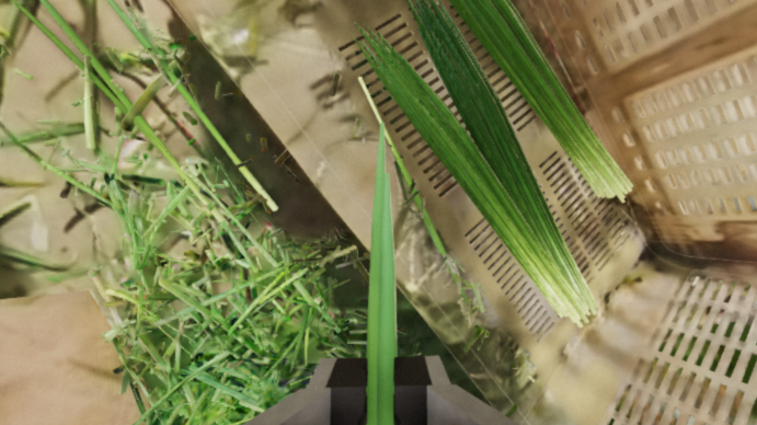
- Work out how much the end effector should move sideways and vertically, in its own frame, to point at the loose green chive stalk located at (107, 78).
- left: 25.4 cm, up: 18.4 cm
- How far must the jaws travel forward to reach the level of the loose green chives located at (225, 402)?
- 19.6 cm
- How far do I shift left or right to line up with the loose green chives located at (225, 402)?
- left: 16.9 cm
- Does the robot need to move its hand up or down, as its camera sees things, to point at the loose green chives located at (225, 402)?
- down
